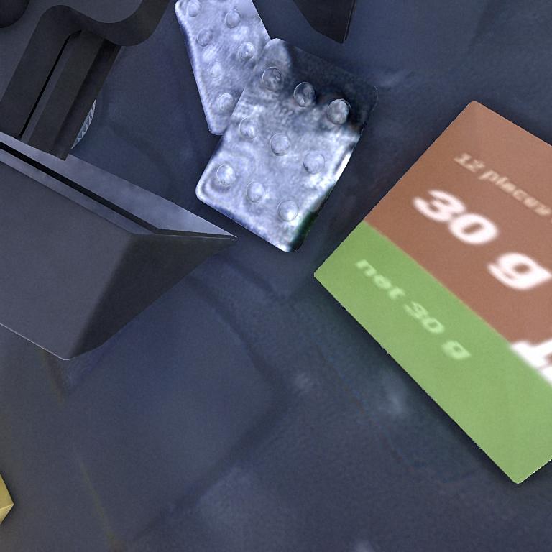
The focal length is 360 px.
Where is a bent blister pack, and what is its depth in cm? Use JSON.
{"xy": [303, 156], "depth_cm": 12.8}
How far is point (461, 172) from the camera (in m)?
0.106
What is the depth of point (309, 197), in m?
0.126
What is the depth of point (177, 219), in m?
0.079
